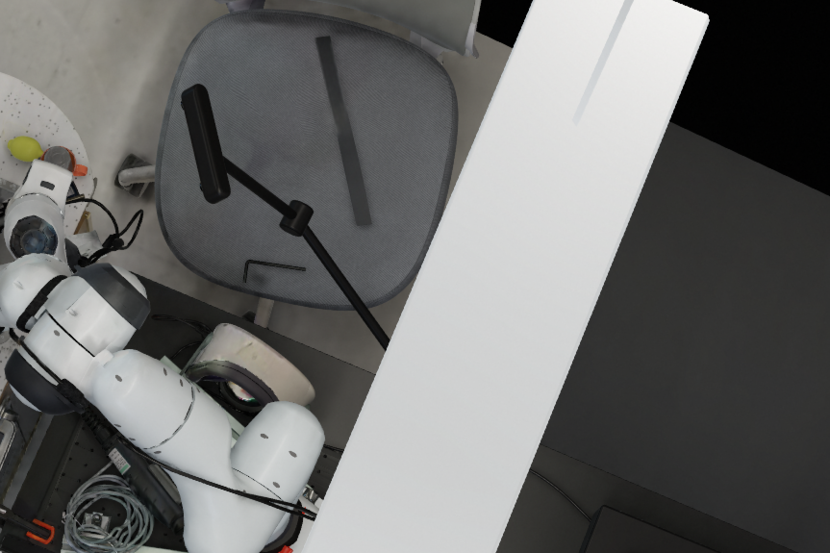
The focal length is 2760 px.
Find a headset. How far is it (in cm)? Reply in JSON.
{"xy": [243, 360], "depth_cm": 402.8}
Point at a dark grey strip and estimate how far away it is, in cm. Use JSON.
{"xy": [347, 138], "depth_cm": 452.4}
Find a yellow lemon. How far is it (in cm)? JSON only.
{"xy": [26, 145], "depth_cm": 436.6}
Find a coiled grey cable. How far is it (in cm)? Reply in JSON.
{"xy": [136, 503], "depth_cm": 410.1}
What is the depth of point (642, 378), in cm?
493.6
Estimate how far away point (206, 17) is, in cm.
505.3
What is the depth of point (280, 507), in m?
3.715
